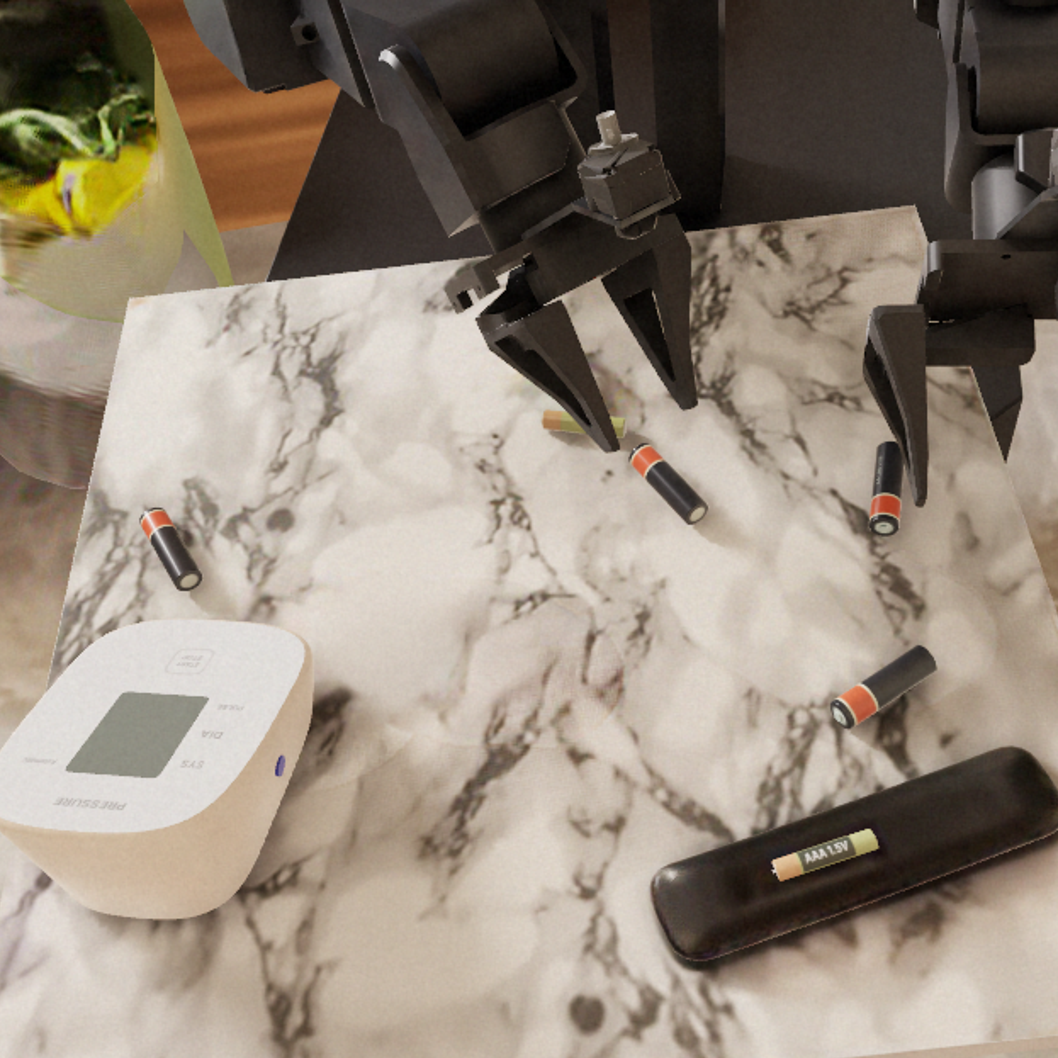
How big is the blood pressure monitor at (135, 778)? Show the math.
Real size ~ 13.2 cm
Edges: (84, 904), (202, 620)
Size in pixels = sqrt((202 - 84)**2 + (904 - 620)**2) = 308 px
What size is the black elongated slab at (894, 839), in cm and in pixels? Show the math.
Real size ~ 16.8 cm
Edges: (659, 922), (1054, 783)
Size in pixels = sqrt((1054 - 659)**2 + (922 - 783)**2) = 419 px
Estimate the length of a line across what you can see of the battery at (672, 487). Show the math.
Real size ~ 5.1 cm
Edges: (634, 448), (702, 519)
Size in pixels = sqrt((702 - 634)**2 + (519 - 448)**2) = 98 px
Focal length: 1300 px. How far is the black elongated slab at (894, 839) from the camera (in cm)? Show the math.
Distance = focal length * real size / size in pixels = 1300 * 16.8 / 419 = 52.1 cm
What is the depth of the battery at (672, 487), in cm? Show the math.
Distance = focal length * real size / size in pixels = 1300 * 5.1 / 98 = 67.7 cm
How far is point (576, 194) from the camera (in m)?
0.565
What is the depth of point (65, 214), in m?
1.062
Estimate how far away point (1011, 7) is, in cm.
58.2
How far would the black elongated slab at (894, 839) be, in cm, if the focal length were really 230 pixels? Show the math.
Distance = focal length * real size / size in pixels = 230 * 16.8 / 419 = 9.2 cm
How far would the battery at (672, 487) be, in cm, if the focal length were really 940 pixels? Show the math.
Distance = focal length * real size / size in pixels = 940 * 5.1 / 98 = 48.9 cm
